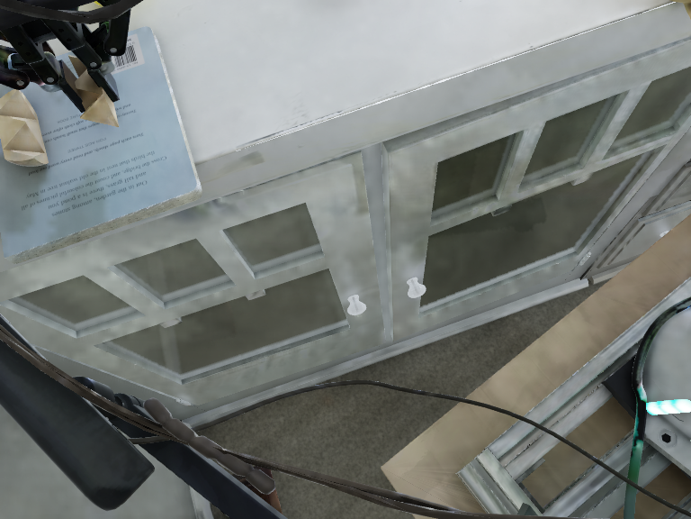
Query: How far from the camera would you say the surface at (313, 458) is? Use m.
Result: 1.418 metres
Query: Camera-to-surface at (221, 71) range? Use m.
Result: 0.515 metres
Query: Taking depth into account, what's the distance between the surface at (339, 398) and the surface at (311, 369)? Use m.
Result: 0.112 metres
Query: What is the true 3D distance from the surface at (595, 39) to the surface at (490, 122)? Use m.
Result: 0.129 metres
Query: Depth of the surface at (595, 39) from the viewer? Use m.
Result: 0.512 metres
Query: What distance separates the surface at (34, 96) from the camera? Use m.
Result: 0.503 metres
